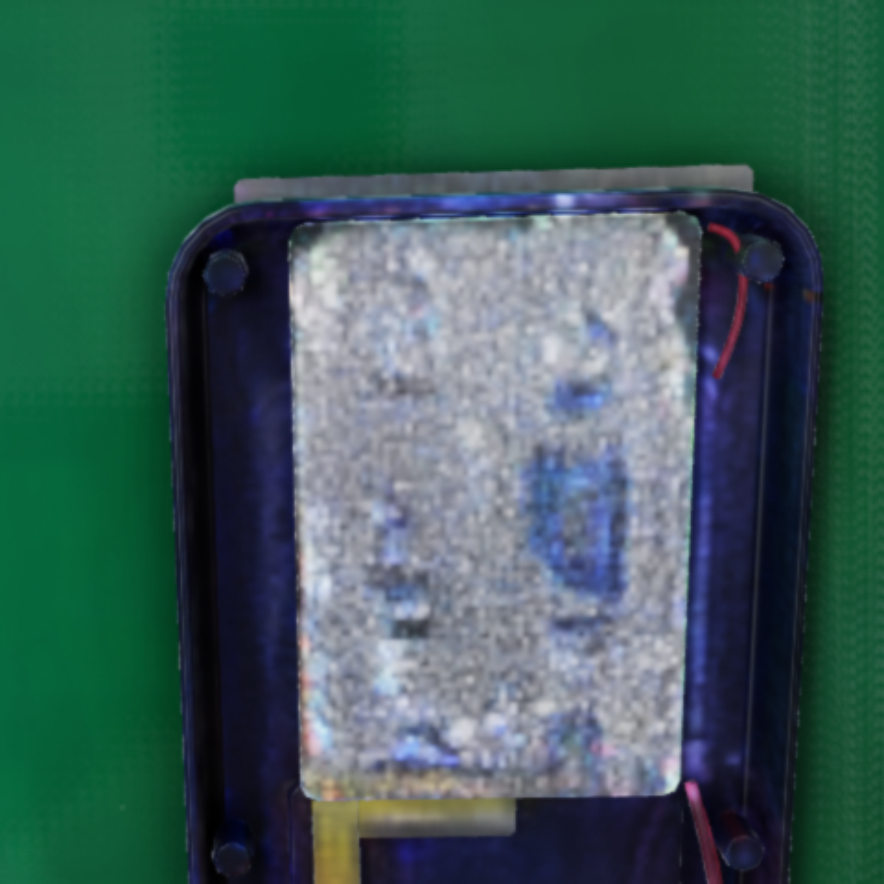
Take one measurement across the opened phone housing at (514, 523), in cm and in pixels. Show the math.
Physical span ≈ 5.6 cm
Edge pixels: (173, 523), (809, 523)
Span in pixels = 809 − 173 = 636 px
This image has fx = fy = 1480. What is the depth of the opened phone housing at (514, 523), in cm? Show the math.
Depth = focal length × physical span / span in pixels = 1480 × 5.6 / 636 = 13.0 cm
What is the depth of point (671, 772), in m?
0.134
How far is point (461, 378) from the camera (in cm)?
12.7
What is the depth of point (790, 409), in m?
0.128
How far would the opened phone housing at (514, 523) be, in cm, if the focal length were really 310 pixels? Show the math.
Depth = focal length × physical span / span in pixels = 310 × 5.6 / 636 = 2.7 cm
